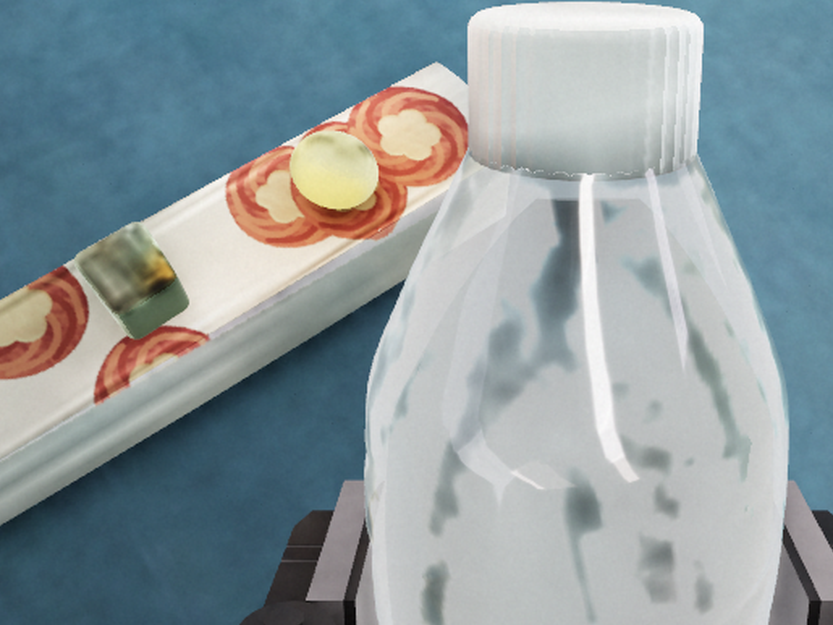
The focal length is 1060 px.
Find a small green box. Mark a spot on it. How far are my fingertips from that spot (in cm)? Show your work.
Where the fingertips would meet: at (567, 535), depth ~ 17.7 cm
Small green box: at (143, 303), depth ~ 27.5 cm
Forward = object depth - fingertip depth = 27.5 - 17.7 = 9.8 cm
Right of the fingertips ~ -10.5 cm
Down from the fingertips ~ -4.1 cm
Straight-line distance = sqrt(forward**2 + right**2 + down**2) = sqrt(9.8**2 + (-10.5)**2 + (-4.1)**2) = 14.9 cm
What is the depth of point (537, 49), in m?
0.124
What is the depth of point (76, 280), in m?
0.295
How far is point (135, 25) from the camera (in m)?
0.380
